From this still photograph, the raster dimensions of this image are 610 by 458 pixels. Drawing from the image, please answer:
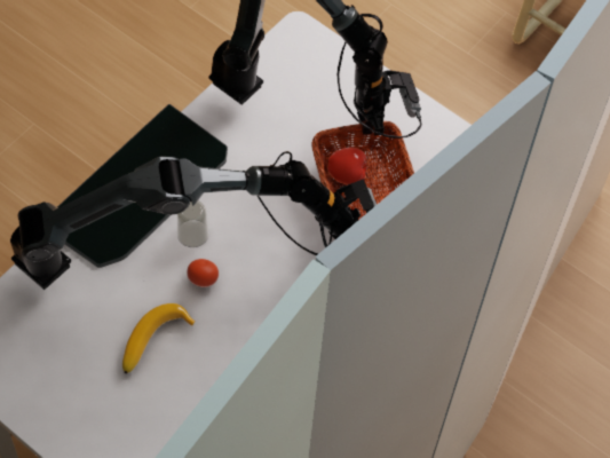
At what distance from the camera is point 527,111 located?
1.82 meters

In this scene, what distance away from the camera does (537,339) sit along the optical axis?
3.75 meters

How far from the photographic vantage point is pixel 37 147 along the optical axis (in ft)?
13.11

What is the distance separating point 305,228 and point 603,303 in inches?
44.78

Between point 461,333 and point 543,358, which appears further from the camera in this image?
point 543,358

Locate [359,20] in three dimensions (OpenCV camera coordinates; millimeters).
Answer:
(108, -410, 2817)

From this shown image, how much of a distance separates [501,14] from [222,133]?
146.0cm

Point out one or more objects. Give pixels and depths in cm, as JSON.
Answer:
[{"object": "orange round fruit", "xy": [207, 268], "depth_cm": 290.4}, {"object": "stool", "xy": [527, 12], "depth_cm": 408.4}, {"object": "apple", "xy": [350, 166], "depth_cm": 298.7}, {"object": "yellow banana", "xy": [147, 325], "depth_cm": 285.3}]

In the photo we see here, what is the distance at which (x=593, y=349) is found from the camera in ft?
12.29

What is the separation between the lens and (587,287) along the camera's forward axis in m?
3.84

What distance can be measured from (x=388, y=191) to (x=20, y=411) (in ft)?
2.92

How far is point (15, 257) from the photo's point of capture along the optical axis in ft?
9.40

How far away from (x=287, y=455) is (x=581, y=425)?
5.849 feet

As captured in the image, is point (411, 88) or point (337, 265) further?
point (411, 88)

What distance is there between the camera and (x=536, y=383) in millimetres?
3692

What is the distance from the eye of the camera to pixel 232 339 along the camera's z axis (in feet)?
9.47

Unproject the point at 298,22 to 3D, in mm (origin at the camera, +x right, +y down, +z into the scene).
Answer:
(-16, -475, 3304)

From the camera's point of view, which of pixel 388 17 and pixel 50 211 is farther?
pixel 388 17
